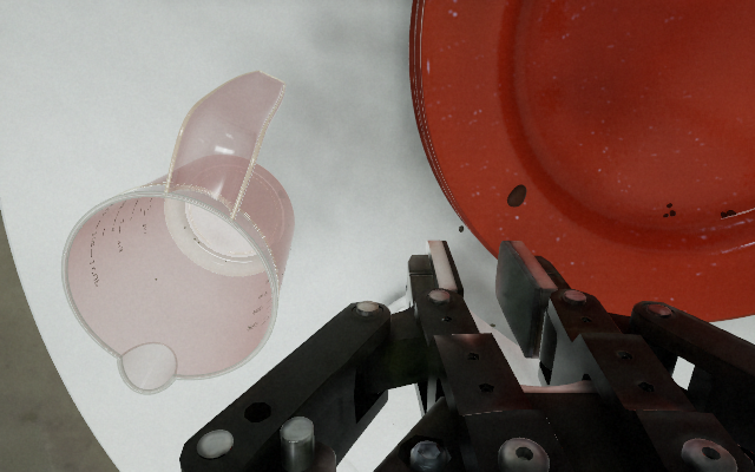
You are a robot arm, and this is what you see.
Tell me the end-effector-frame translation to the surface at <123, 85>. -> 6.0 inches to the left, 1.9 inches up, 4.1 inches forward.
For the translucent pink container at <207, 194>, what's the left/right correction for the gripper? -> 3.7 inches to the left.
How far in front of the tool tip does the translucent pink container sit along the gripper's axis, ignoring sideways offset? -> About 1.0 inches.
How far ahead of your fingertips is the surface at <736, 119>, counting only the way the gripper faces? -> About 3.0 inches.
